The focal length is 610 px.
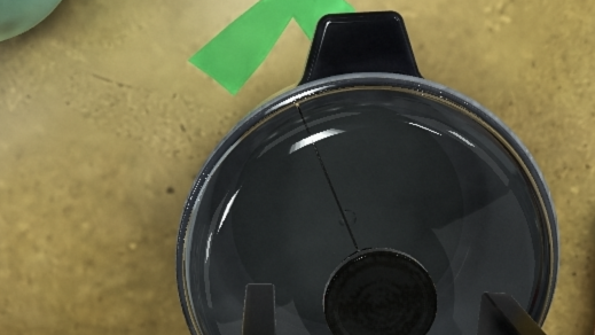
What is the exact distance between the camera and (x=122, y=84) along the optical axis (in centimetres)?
24.6

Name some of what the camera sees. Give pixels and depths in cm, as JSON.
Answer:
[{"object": "grey pot", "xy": [378, 47], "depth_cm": 18.9}]

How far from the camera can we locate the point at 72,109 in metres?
0.248

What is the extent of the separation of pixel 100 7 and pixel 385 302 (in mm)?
159

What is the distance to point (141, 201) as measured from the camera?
0.256 metres

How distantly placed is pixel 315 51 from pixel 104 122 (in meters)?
0.105

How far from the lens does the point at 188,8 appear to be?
9.51 inches

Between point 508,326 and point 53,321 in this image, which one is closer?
point 508,326

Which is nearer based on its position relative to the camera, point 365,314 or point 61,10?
point 365,314

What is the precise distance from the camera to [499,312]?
0.491 feet

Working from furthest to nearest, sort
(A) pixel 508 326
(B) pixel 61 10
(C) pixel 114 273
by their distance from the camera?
(C) pixel 114 273 → (B) pixel 61 10 → (A) pixel 508 326

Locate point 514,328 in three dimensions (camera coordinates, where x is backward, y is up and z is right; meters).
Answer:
(-0.141, -0.036, 0.049)

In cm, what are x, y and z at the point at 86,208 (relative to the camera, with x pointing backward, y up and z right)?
(-25.6, -1.7, -8.9)

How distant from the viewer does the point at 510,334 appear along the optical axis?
0.142 meters

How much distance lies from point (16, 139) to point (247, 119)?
4.60 inches

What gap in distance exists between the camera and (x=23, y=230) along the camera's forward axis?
25.7 cm

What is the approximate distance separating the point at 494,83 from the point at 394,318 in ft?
0.397

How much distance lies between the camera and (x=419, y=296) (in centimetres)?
17.2
